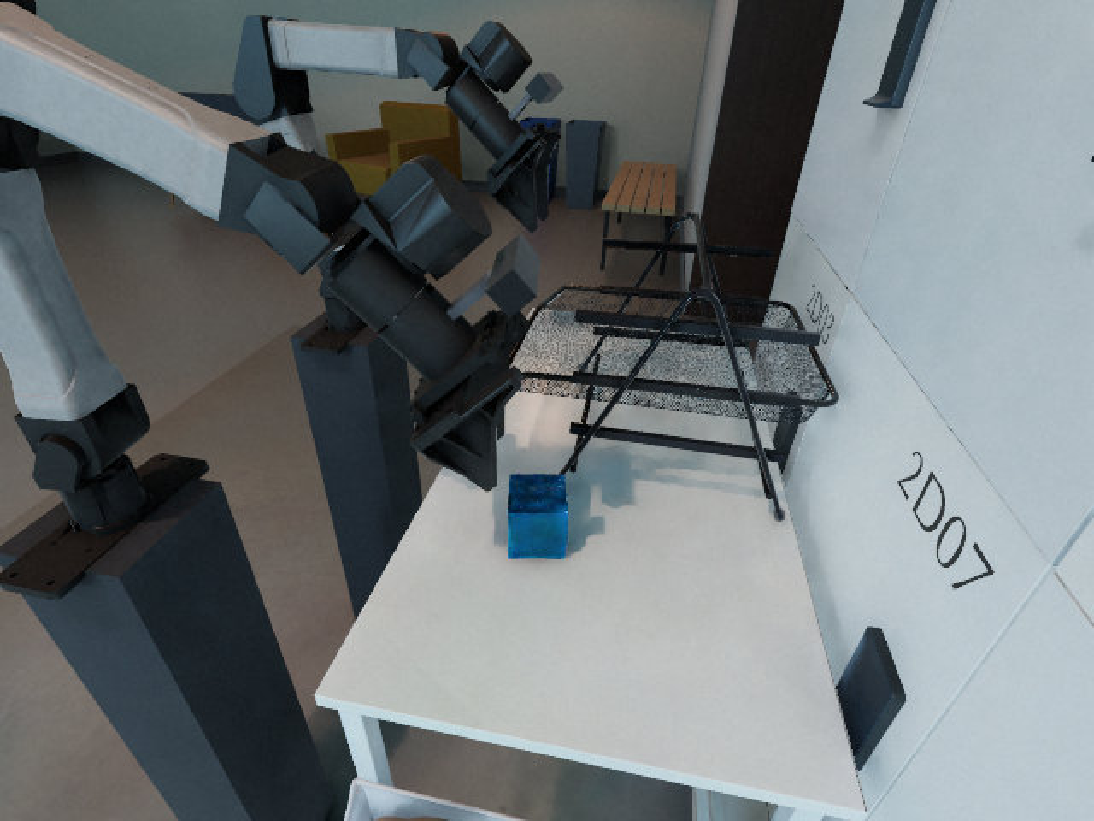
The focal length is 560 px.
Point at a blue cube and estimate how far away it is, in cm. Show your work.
Location: (527, 524)
Endpoints: (538, 474), (538, 557)
Size in the image = 557 − 474 = 83 px
True size ≈ 8.0 cm
Depth = focal length × true size ÷ size in the image = 560 × 8.0 ÷ 83 = 54.0 cm
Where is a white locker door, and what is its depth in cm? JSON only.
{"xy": [860, 170], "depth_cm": 61.3}
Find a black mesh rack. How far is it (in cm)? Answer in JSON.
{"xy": [746, 334], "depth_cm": 51.2}
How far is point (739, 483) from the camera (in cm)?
66.3
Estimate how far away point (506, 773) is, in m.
1.090
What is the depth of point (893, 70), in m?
0.532
